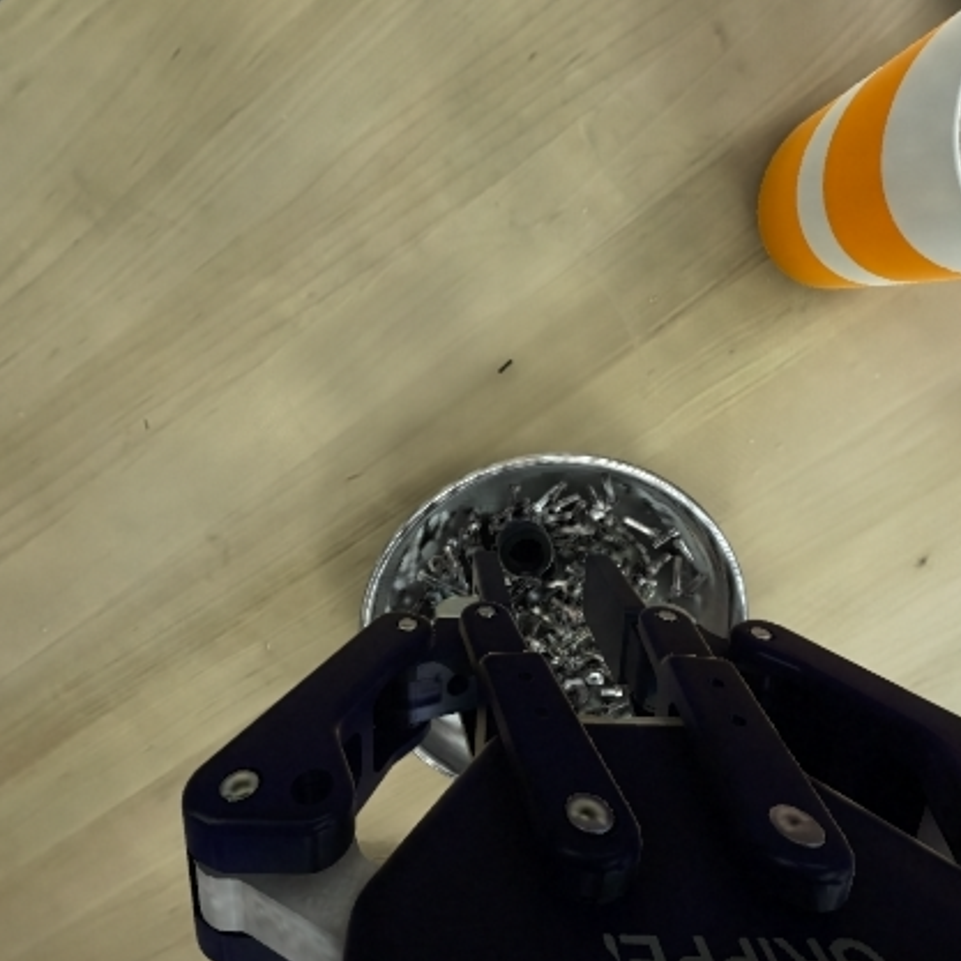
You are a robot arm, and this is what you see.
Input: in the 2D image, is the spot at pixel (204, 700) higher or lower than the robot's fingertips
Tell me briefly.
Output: In the 2D image, the spot at pixel (204, 700) appears lower than the robot's fingertips.
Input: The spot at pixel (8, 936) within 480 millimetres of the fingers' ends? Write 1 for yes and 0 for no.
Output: 1
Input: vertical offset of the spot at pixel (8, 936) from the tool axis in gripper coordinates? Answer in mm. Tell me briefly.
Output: Move the gripper 241 millimetres down.
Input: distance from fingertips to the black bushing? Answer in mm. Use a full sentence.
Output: Measured at the fingertips, my distance to the black bushing is 35 millimetres.
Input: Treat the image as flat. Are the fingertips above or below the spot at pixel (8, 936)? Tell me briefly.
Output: In the image, the fingertips are above the spot at pixel (8, 936).
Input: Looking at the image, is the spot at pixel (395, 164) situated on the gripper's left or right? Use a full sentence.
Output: Relative to the gripper, the spot at pixel (395, 164) is on the left.
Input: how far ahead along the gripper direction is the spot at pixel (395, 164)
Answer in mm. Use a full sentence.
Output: The forward distance from the fingertips along the approach axis to the spot at pixel (395, 164) is 62 millimetres.
